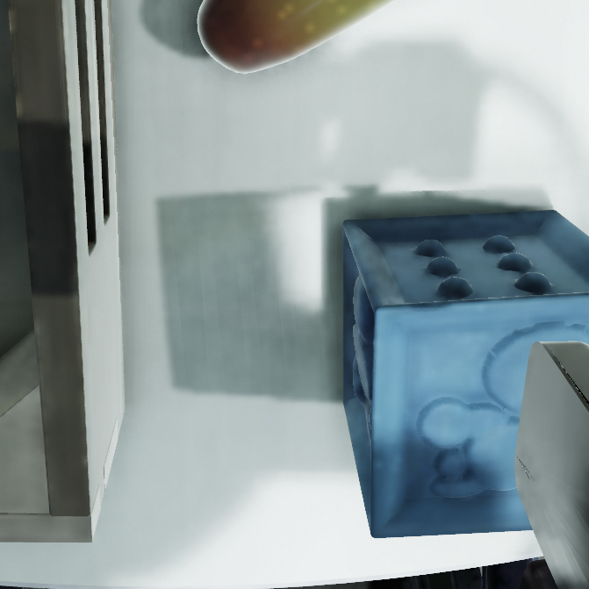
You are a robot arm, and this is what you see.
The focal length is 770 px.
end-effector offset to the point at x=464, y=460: right: 0.047 meters, then down: 0.041 meters, then forward: 0.038 meters
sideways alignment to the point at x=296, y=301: right: 0.015 meters
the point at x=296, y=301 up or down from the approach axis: down
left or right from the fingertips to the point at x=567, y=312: right
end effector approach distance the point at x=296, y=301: 0.088 meters
